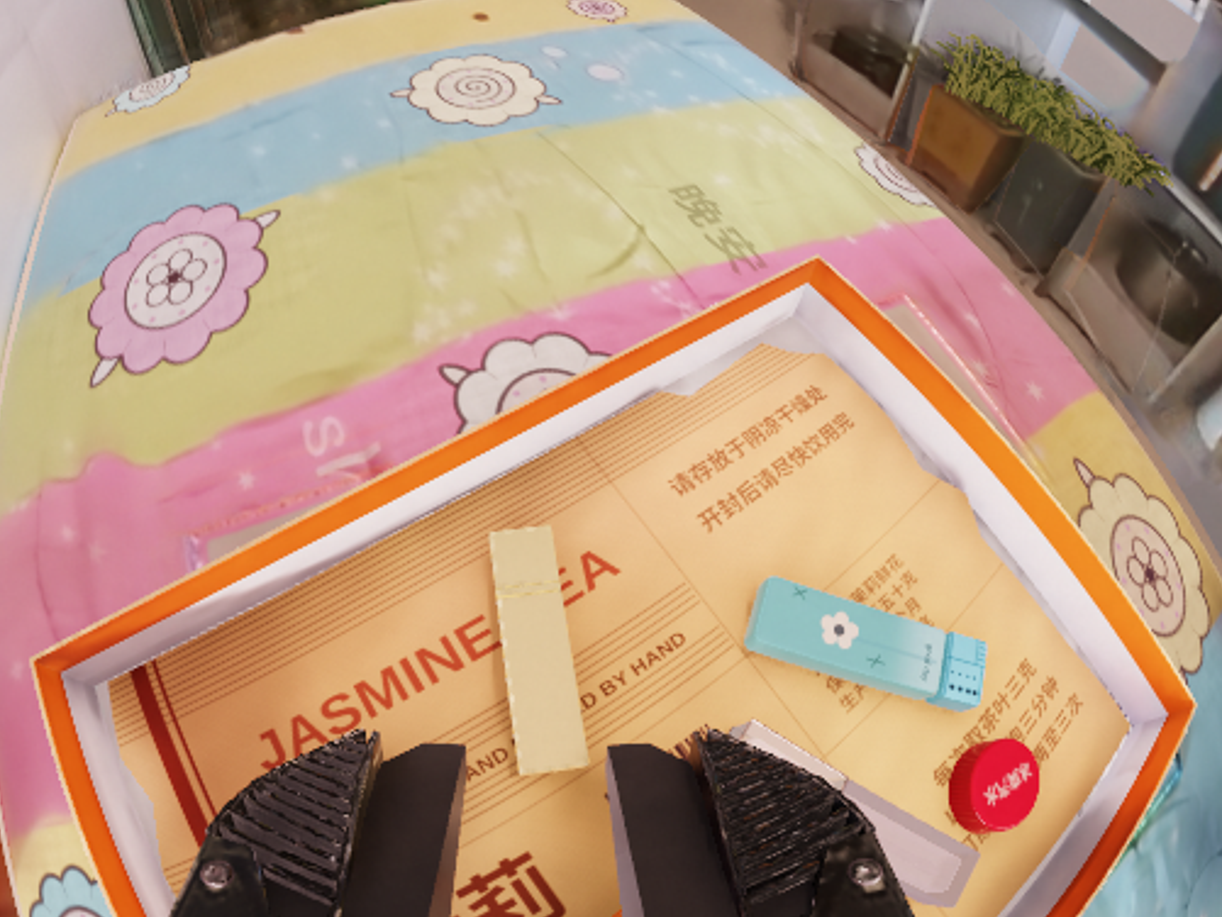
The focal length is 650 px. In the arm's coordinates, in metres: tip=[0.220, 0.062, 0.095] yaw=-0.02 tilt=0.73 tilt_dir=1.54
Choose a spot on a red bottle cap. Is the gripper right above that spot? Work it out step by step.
Red bottle cap: at (991, 771)
Spot straight below the gripper: (535, 763)
Offset right in the picture ≈ 0.136 m
Offset up in the picture ≈ -0.020 m
Picture right, in the arm's axes = (cos(yaw), sin(yaw)) = (cos(-0.02), sin(-0.02)) = (1.000, -0.020)
Picture up, in the arm's axes = (-sin(yaw), cos(yaw)) = (0.020, 1.000)
Move = offset right * picture right + offset up * picture up = 0.136 * (1.000, -0.020) + (-0.020) * (0.020, 1.000) = (0.136, -0.023) m
Goal = tip + move = (0.220, 0.062) + (0.136, -0.023) = (0.356, 0.039) m
Length of the move = sqrt(0.136^2 + (-0.023)^2) = 0.138 m
Lined up (within 0.02 m)? 0.138 >= 0.02, so no
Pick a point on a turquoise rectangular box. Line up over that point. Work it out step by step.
Turquoise rectangular box: at (886, 645)
Spot straight below the gripper: (535, 763)
Offset right in the picture ≈ 0.104 m
Offset up in the picture ≈ 0.026 m
Picture right, in the arm's axes = (cos(yaw), sin(yaw)) = (cos(-0.02), sin(-0.02)) = (1.000, -0.020)
Picture up, in the arm's axes = (-sin(yaw), cos(yaw)) = (0.020, 1.000)
Move = offset right * picture right + offset up * picture up = 0.104 * (1.000, -0.020) + 0.026 * (0.020, 1.000) = (0.105, 0.024) m
Goal = tip + move = (0.220, 0.062) + (0.105, 0.024) = (0.325, 0.086) m
Length of the move = sqrt(0.105^2 + 0.024^2) = 0.108 m
Lined up already (within 0.02 m)? 0.108 >= 0.02, so no
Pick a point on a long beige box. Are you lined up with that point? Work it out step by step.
Long beige box: at (530, 545)
Spot straight below the gripper: (535, 763)
Offset right in the picture ≈ -0.001 m
Offset up in the picture ≈ 0.059 m
Picture right, in the arm's axes = (cos(yaw), sin(yaw)) = (cos(-0.02), sin(-0.02)) = (1.000, -0.020)
Picture up, in the arm's axes = (-sin(yaw), cos(yaw)) = (0.020, 1.000)
Move = offset right * picture right + offset up * picture up = -0.001 * (1.000, -0.020) + 0.059 * (0.020, 1.000) = (0.000, 0.059) m
Goal = tip + move = (0.220, 0.062) + (0.000, 0.059) = (0.220, 0.121) m
Length of the move = sqrt(0.000^2 + 0.059^2) = 0.059 m
Lined up (within 0.02 m)? 0.059 >= 0.02, so no
